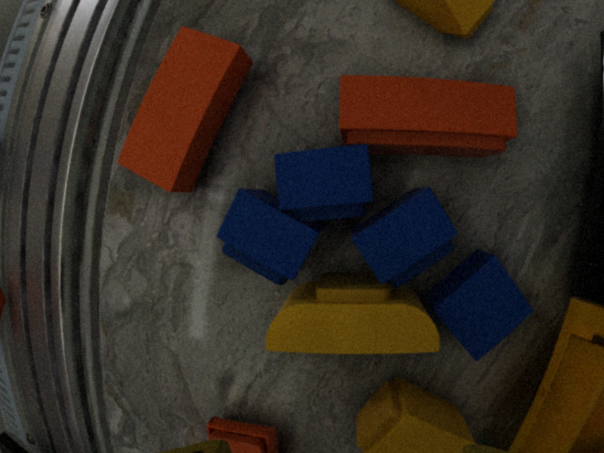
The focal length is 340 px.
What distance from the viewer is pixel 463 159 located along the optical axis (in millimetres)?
132

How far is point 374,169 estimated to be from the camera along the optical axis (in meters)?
0.139

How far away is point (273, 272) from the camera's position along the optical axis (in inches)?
4.67

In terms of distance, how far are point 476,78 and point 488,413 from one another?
0.556ft

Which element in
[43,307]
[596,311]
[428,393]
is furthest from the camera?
[43,307]

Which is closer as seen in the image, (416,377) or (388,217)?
(388,217)

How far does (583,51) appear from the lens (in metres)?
0.115

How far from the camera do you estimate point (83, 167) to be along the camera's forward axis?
186 mm

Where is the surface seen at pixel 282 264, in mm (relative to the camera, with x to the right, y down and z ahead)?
(-7, 13, 115)

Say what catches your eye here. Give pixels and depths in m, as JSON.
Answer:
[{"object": "blue toy brick", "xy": [470, 307], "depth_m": 0.114}, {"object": "yellow curved toy brick", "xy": [354, 307], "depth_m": 0.113}, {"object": "orange toy brick", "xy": [195, 82], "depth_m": 0.122}]

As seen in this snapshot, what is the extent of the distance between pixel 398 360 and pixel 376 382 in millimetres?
16

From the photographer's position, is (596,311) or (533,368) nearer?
(596,311)

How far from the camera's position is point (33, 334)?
18.4cm

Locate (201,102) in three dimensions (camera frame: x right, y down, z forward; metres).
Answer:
(-0.040, -0.047, 0.123)

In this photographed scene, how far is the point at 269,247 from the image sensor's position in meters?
0.115

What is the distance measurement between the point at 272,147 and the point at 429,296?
0.092 meters

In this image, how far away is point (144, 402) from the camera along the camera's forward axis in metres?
0.170

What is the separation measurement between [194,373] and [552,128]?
0.217m
